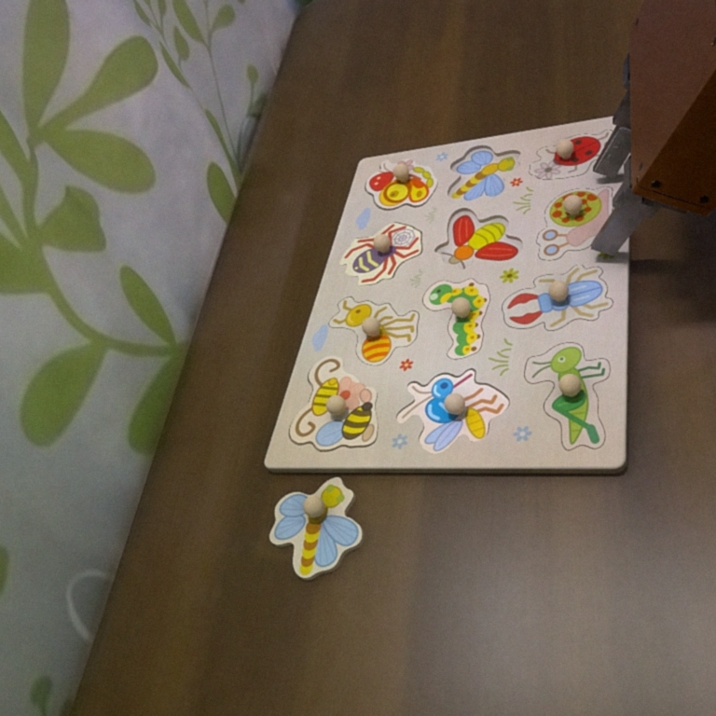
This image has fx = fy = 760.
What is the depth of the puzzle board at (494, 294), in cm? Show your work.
True span ≈ 22.3 cm
Endpoints: (317, 294), (629, 295)
Apparent span = √((629 - 317)² + (295 - 294)²) = 312 px
Distance = focal length × true span / apparent span = 760 × 22.3 / 312 = 54.3 cm
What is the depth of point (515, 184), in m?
0.562
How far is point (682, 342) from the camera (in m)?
0.442
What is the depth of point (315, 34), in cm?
82.7
